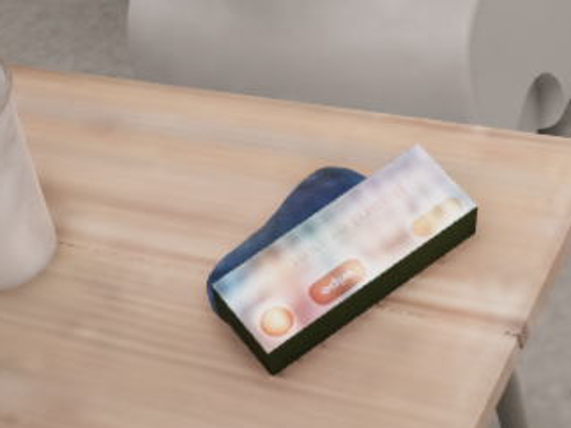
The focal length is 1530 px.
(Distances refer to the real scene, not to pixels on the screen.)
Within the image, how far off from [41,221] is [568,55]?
0.729 m

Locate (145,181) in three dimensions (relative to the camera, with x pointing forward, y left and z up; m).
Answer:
(0.976, 0.089, 0.021)

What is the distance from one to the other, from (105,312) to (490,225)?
0.231 m

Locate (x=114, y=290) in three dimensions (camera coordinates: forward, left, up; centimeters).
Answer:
(91.3, 10.3, -4.6)

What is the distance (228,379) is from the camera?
2.757 feet

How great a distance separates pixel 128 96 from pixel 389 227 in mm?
275

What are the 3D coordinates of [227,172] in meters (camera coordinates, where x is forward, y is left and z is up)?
(0.961, 0.037, 0.026)

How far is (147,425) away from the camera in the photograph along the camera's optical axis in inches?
32.78

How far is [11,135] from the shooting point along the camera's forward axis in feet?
2.871

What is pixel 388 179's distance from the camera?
855 millimetres

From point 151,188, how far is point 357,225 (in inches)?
7.10

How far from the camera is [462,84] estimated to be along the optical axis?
1311 mm

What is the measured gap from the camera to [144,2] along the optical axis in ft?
4.736

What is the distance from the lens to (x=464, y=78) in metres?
1.308

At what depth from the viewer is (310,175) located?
90.9 cm

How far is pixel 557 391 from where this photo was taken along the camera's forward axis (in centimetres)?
132.9
